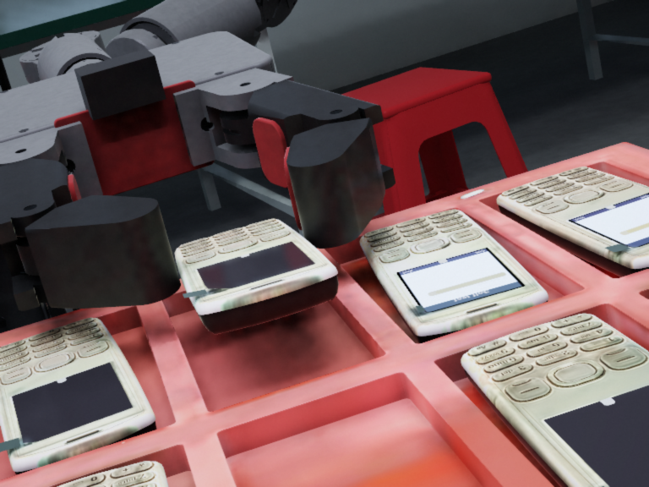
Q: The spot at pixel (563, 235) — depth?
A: The camera is 51.7 centimetres from the spot at pixel (563, 235).
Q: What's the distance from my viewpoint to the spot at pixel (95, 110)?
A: Maybe 62.6 centimetres.
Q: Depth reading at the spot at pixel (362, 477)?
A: About 38.4 centimetres.
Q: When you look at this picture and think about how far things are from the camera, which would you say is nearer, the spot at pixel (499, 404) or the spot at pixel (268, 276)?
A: The spot at pixel (499, 404) is nearer the lens.
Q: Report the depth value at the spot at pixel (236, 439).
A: Maybe 41.8 centimetres.
